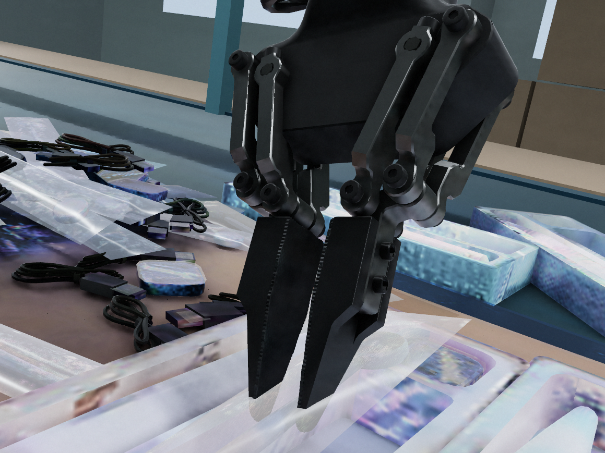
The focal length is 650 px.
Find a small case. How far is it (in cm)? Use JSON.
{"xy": [166, 278], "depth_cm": 38.2}
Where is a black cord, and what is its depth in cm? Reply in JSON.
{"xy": [163, 337], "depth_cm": 31.0}
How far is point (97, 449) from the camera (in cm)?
18.9
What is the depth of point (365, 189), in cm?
18.2
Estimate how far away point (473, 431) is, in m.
0.22
